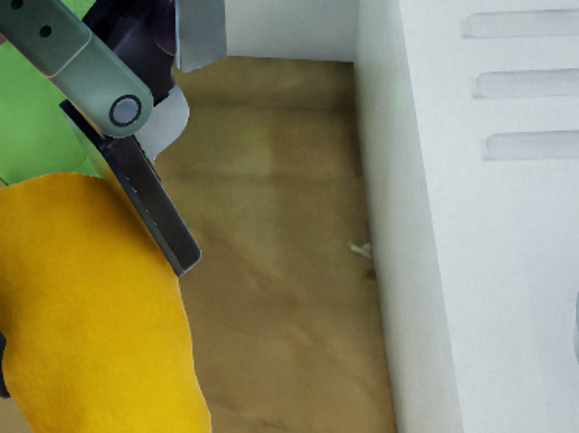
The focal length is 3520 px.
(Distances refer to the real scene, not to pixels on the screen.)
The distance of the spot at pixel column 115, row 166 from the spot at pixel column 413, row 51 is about 15cm.
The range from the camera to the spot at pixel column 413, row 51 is 80cm.
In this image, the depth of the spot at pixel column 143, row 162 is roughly 67cm.
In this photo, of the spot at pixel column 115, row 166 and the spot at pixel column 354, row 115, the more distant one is the spot at pixel column 354, row 115.
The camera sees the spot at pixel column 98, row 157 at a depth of 68cm.
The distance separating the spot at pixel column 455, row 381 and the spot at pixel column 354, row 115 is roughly 19cm.
